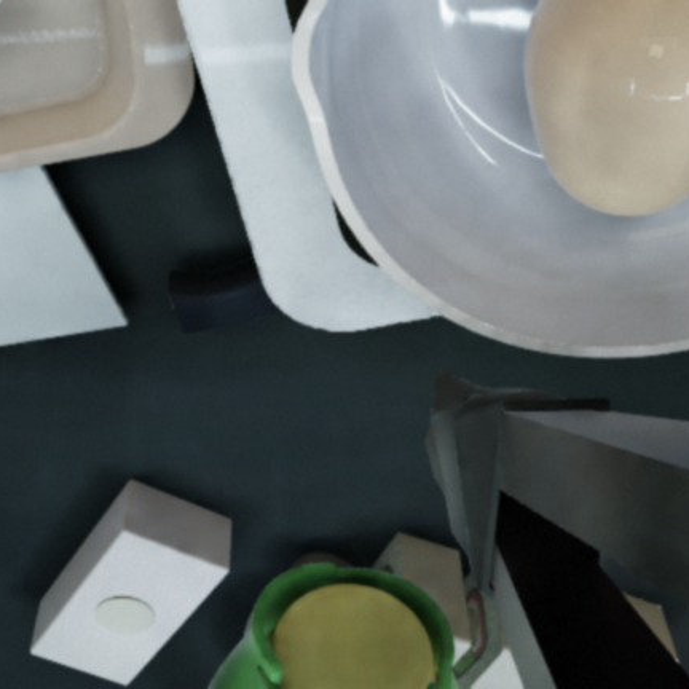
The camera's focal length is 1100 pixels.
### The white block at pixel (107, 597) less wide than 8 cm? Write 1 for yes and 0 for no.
1

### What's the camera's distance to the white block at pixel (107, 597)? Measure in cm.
33.8

